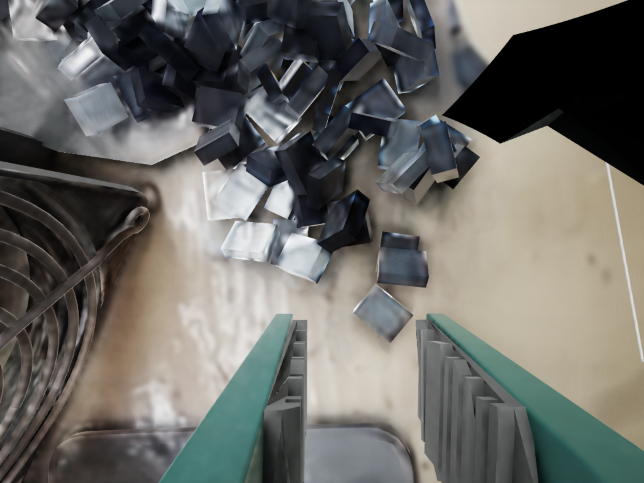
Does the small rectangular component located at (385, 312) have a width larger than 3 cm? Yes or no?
no

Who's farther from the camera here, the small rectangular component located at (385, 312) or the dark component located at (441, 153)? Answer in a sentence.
I'd go with the small rectangular component.

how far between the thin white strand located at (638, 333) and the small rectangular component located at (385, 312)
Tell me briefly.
Looks like 7 cm.

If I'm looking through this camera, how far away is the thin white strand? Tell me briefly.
Somewhere near 10 cm.

